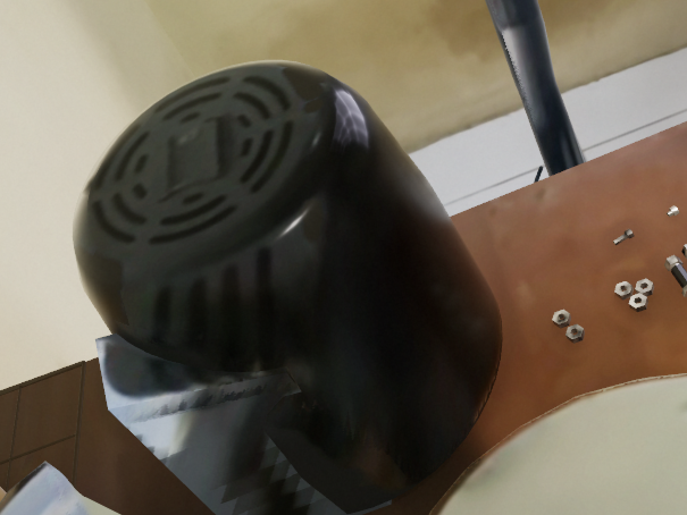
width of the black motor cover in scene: 14.1 cm
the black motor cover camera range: 36.2 cm
